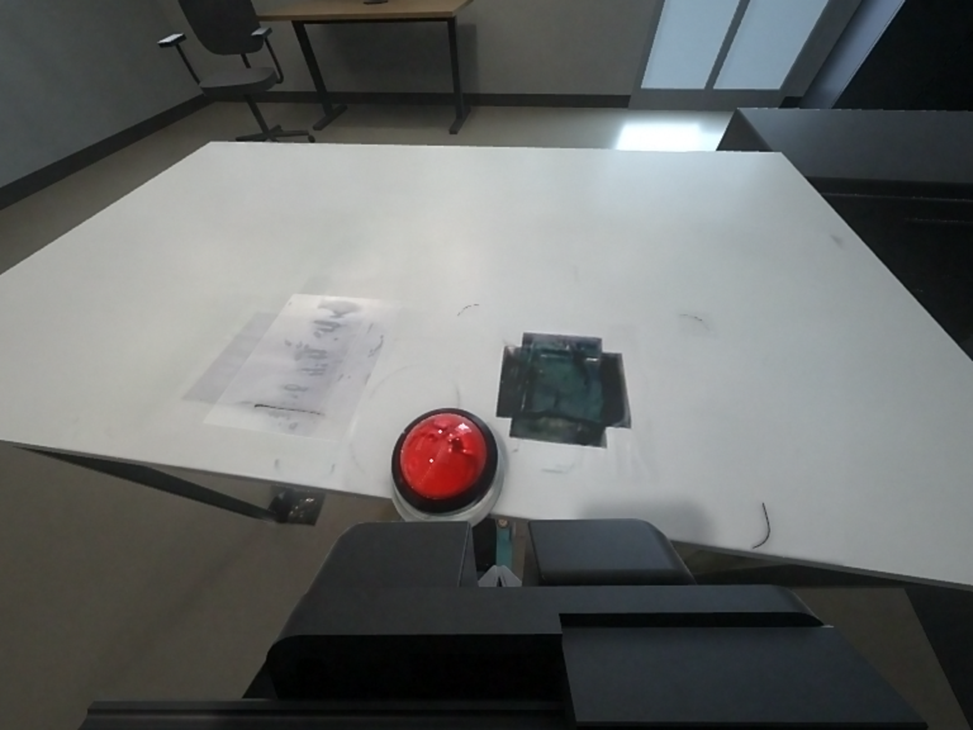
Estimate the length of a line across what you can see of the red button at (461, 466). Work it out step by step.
Actual size ≈ 10.9 cm
Opposite edges: (391, 460), (504, 471)
Apparent size = √((504 - 391)² + (471 - 460)²) = 114 px
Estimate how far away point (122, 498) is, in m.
1.05
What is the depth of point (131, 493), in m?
1.06
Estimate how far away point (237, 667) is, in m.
0.80
